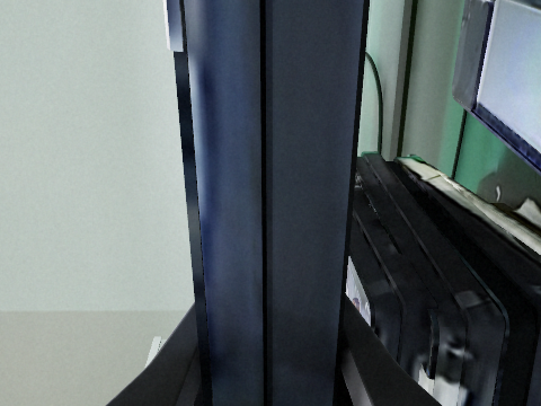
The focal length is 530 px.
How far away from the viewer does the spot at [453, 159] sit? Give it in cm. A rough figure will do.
57 centimeters from the camera.

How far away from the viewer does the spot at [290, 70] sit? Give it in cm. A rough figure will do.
8 centimeters from the camera.

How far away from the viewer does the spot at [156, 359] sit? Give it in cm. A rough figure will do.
9 centimeters from the camera.

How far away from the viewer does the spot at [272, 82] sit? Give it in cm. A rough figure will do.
8 centimeters from the camera.

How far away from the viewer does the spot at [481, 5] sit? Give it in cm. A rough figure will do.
28 centimeters from the camera.

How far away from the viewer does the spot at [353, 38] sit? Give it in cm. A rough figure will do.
7 centimeters from the camera.

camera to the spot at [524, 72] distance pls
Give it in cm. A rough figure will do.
The camera is 23 centimeters from the spot at [524, 72].

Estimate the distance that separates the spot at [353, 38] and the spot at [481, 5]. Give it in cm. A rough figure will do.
Somewhere around 24 centimeters.

